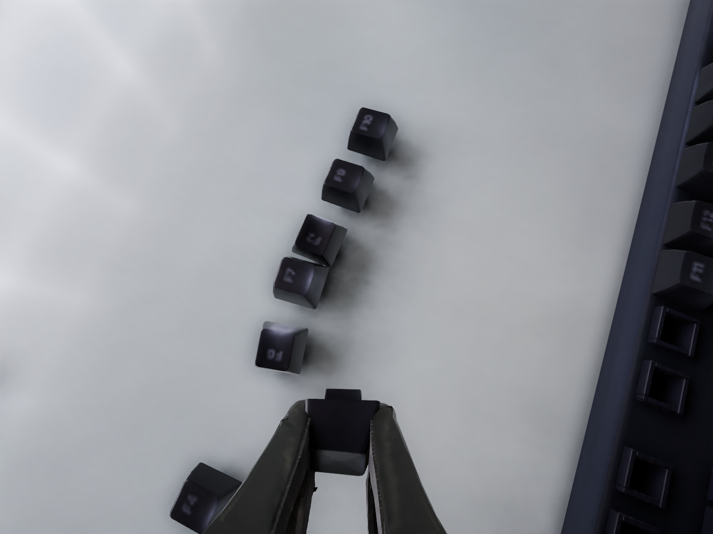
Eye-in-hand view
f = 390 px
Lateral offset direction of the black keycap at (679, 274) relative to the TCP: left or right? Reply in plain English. Right, that's it.
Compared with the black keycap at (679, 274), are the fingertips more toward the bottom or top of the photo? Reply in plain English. The fingertips are closer to the bottom edge than the black keycap at (679, 274).
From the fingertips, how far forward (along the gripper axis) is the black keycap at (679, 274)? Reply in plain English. Looks like 0.05 m.
